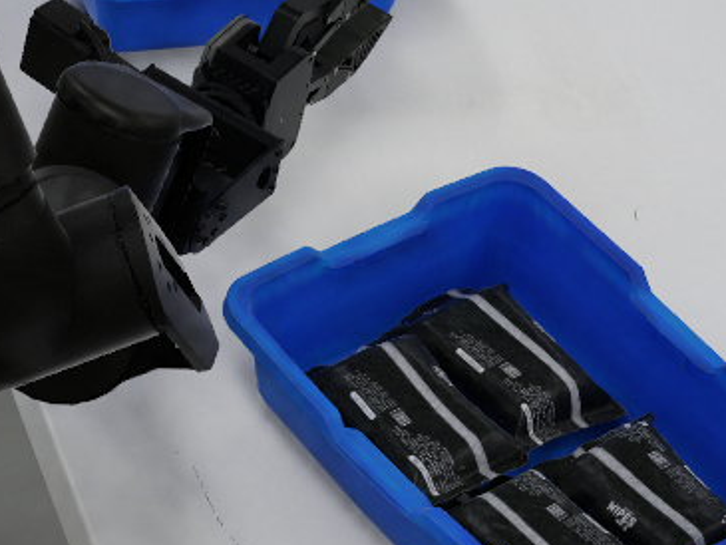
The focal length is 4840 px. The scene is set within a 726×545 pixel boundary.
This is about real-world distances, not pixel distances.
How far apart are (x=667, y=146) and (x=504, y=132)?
10.5 centimetres

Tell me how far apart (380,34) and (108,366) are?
1.649 feet

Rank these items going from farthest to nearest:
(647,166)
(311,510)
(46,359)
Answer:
(647,166) > (311,510) > (46,359)

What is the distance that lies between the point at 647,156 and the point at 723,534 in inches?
14.25

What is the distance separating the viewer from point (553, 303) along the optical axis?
9.548 feet

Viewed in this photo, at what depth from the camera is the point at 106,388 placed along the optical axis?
100.20 inches

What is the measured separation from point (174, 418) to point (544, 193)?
0.27m

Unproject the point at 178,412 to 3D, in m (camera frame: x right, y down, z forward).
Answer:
(-0.108, 0.082, 2.830)

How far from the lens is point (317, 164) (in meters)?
3.01

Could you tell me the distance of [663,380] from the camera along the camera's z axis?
112.34 inches

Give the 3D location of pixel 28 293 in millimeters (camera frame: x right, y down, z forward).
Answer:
(-165, 10, 2392)

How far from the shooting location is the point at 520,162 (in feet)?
9.96

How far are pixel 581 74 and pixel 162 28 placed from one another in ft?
0.91

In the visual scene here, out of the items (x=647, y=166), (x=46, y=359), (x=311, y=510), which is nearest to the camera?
(x=46, y=359)

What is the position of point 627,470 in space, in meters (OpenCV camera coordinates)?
(0.153, 0.114, 2.796)

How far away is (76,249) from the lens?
95.53 inches

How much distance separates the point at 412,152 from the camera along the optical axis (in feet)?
9.94

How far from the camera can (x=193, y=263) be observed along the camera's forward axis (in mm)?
2925

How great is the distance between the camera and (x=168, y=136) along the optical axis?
2.68 meters

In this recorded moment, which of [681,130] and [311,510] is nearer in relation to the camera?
[311,510]

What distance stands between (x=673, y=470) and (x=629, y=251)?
0.757 feet

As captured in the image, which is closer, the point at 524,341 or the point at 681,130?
the point at 524,341

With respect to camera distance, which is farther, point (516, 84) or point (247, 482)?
point (516, 84)
